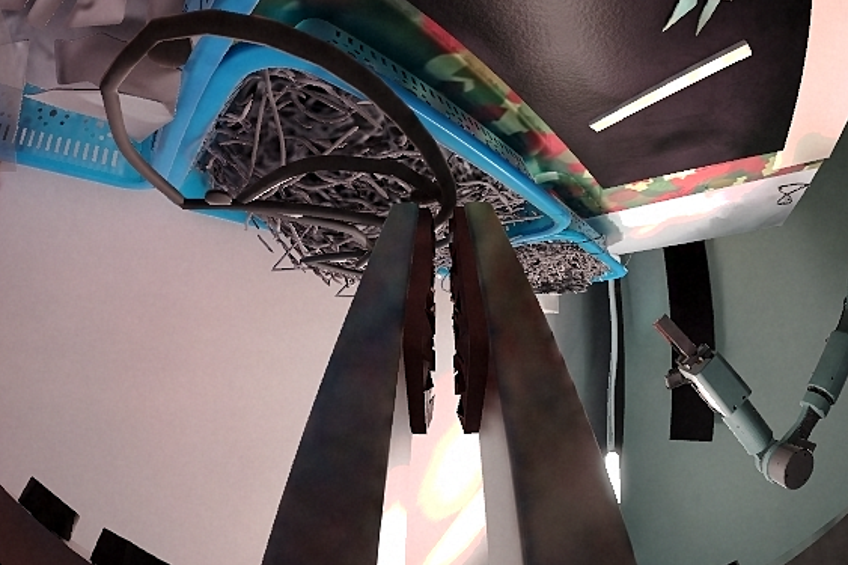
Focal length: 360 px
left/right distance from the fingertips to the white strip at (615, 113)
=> 126 mm to the right
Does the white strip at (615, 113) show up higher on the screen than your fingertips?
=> yep
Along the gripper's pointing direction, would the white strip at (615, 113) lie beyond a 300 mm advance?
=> nope
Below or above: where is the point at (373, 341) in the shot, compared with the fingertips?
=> below
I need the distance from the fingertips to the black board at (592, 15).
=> 164 mm
